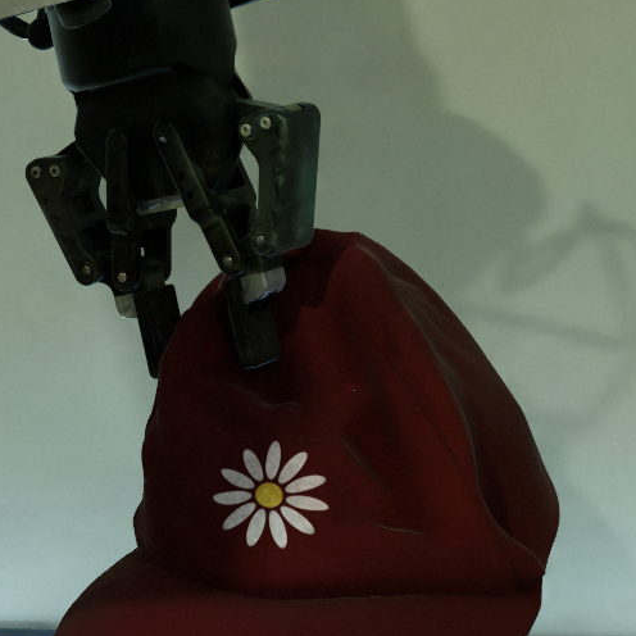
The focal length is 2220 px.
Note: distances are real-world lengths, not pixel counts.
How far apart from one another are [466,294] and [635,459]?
12.4 cm

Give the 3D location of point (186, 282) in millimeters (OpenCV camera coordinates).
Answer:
(-73, -20, 1236)

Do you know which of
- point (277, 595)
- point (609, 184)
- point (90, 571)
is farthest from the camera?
point (90, 571)

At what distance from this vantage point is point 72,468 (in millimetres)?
1295

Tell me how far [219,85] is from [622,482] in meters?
0.391

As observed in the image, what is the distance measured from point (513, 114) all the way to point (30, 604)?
0.431 m

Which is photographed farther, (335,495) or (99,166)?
(99,166)

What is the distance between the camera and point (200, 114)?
0.895 meters

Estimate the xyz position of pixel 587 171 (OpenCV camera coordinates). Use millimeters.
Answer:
(137, -75, 1135)

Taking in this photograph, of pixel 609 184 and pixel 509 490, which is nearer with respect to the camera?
pixel 509 490

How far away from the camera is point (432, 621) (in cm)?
83.6

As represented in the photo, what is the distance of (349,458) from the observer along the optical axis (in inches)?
34.54

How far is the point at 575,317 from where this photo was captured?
3.803 feet

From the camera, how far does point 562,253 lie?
1.152m

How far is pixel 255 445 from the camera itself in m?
0.876

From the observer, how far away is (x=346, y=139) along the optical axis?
1.177 metres

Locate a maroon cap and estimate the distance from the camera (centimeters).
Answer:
[373, 505], 86.9 centimeters

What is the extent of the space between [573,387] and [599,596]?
11.7cm
